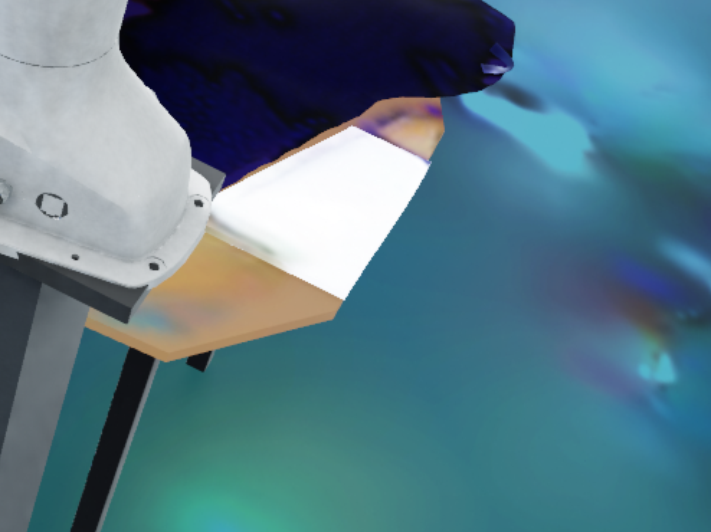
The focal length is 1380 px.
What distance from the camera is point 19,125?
942 millimetres

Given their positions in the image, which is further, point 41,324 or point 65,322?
point 65,322

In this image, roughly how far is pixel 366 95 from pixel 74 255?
0.697 metres

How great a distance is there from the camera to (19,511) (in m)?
1.383

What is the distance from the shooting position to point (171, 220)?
3.357ft

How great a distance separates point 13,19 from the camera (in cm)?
88.9

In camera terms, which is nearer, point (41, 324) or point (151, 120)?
point (151, 120)

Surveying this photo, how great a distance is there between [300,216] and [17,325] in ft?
1.560

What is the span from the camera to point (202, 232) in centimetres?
104.9

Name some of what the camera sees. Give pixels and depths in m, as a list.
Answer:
- white panel (298,206): 1.487 m

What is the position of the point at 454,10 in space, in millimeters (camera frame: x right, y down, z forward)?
(128, -332, 1794)

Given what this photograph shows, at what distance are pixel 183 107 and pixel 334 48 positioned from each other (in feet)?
0.777

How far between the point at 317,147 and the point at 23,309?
58.4 cm

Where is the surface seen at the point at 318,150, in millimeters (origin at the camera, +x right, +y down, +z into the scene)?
(-41, -131, 1560)

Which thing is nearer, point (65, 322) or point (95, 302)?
point (95, 302)

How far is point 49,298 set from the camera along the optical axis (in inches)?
41.85

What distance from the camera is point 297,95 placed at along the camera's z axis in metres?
1.582

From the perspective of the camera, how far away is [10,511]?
1.337 m
